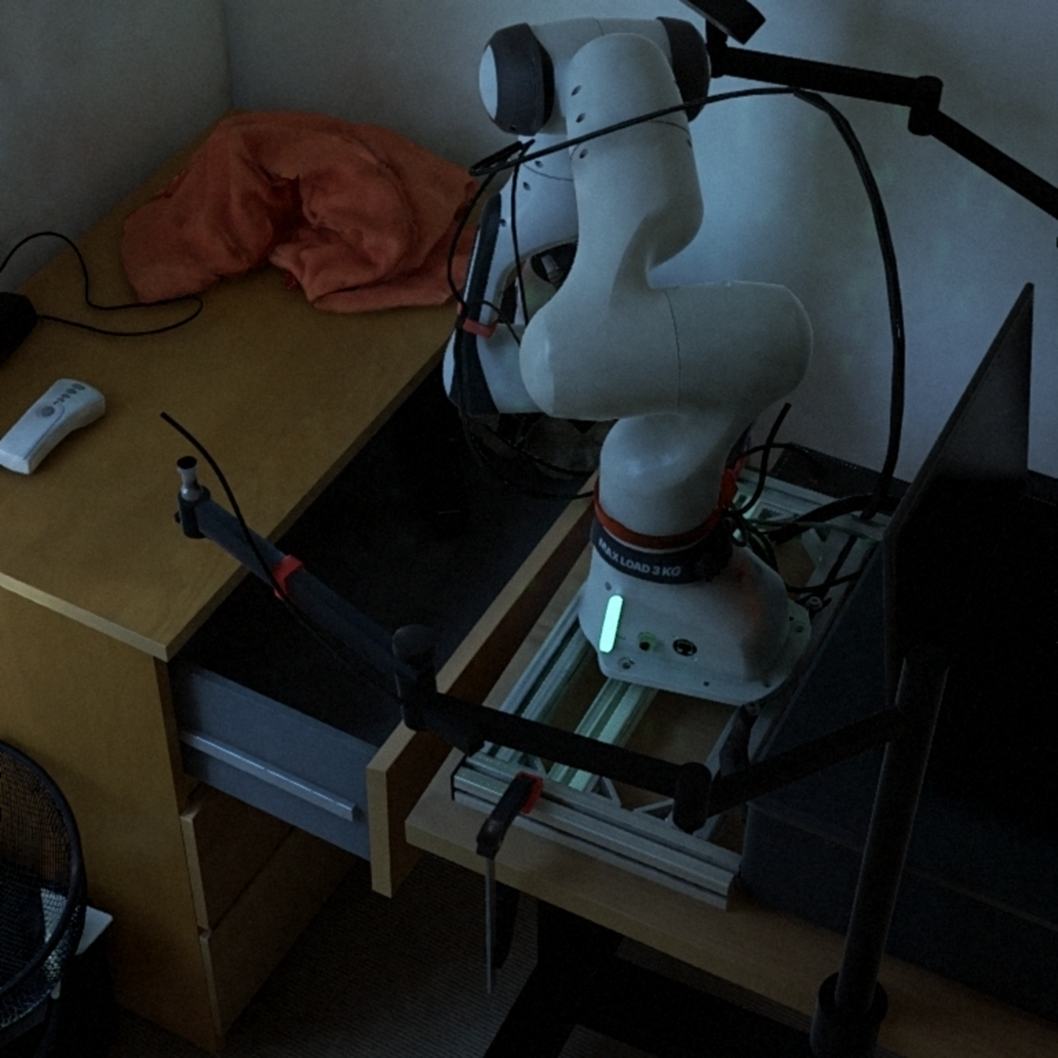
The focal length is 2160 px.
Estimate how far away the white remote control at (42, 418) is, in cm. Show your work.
Actual span ~ 4.8 cm
Endpoints: (32, 406), (60, 440)
Span in the image = sqrt((60 - 32)**2 + (440 - 406)**2) = 44 px
Distance = focal length * actual span / span in the image = 2160 * 4.8 / 44 = 235.6 cm
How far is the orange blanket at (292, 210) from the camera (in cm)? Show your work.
Actual span ~ 36.5 cm
Endpoints: (147, 204), (452, 217)
Span in the image = sqrt((452 - 147)**2 + (217 - 204)**2) = 305 px
Distance = focal length * actual span / span in the image = 2160 * 36.5 / 305 = 258.5 cm
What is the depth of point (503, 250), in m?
2.217
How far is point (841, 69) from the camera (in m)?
2.196
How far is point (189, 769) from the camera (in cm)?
230.5
